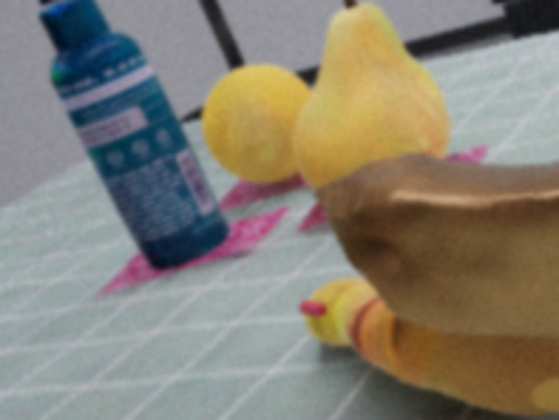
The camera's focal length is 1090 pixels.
The surface at <288, 114> lies at roughly 0.58 metres from the camera.
The surface at <446, 279> lies at roughly 0.25 metres from the camera.
The playing card at pixel <248, 236> lies at roughly 0.54 metres from the camera.
The yellow pear at pixel <350, 123> lies at roughly 0.48 metres from the camera.
The blue spray bottle at pixel <140, 137> lies at roughly 0.52 metres from the camera.
